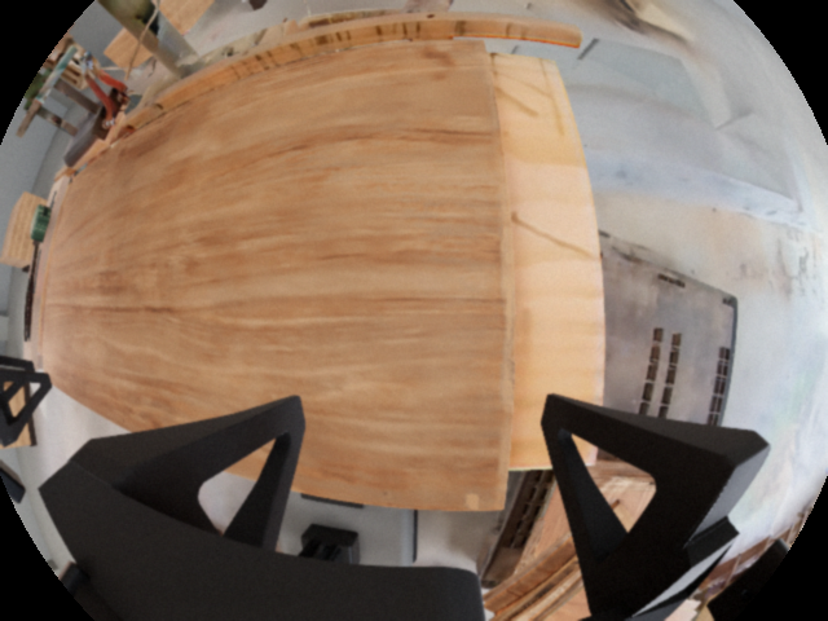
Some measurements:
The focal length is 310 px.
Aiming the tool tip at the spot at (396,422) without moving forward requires 1.3cm to the left and 3.5cm down.
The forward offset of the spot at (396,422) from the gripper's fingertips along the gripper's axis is 4.1cm.
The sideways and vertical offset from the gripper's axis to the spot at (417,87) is 0.2cm to the left and 16.4cm up.
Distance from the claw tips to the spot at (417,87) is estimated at 20.5cm.
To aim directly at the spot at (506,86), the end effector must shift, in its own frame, up.
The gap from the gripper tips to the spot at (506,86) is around 23.3cm.
